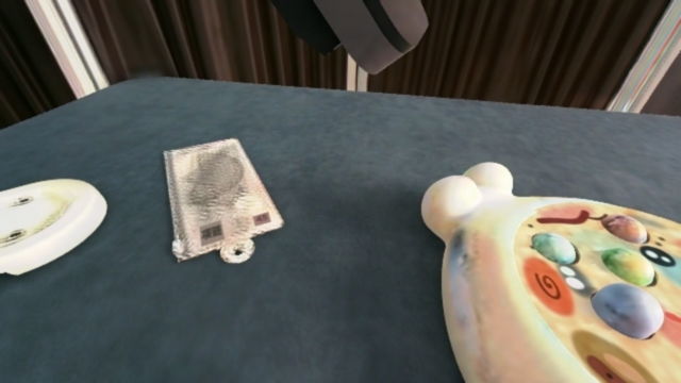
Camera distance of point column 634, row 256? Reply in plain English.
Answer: Estimated at 6.0 inches.
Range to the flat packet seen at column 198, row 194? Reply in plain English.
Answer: It's roughly 10.9 inches from the lens.
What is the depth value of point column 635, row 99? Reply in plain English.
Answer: Looks like 19.1 inches.
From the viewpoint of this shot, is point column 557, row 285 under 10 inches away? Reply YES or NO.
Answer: YES.
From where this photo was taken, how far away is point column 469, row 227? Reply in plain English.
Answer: The camera is 7.6 inches from point column 469, row 227.
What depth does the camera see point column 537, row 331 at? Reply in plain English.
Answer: About 5.1 inches.
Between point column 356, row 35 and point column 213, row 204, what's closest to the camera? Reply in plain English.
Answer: Point column 356, row 35.
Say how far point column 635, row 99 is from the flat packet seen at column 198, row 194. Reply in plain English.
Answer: Around 26.6 inches.
